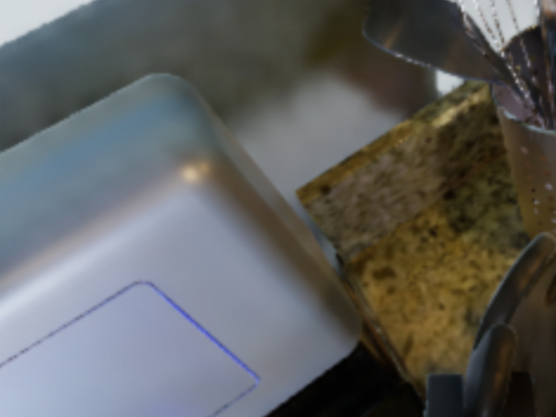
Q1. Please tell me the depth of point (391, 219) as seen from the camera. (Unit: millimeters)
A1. 500 mm

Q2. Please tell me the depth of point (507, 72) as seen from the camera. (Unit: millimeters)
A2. 318 mm

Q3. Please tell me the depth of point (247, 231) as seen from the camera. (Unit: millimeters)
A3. 262 mm

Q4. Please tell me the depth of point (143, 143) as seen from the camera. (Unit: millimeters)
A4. 258 mm

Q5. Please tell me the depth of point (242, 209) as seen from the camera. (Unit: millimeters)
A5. 258 mm

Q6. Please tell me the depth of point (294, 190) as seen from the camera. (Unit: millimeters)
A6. 470 mm

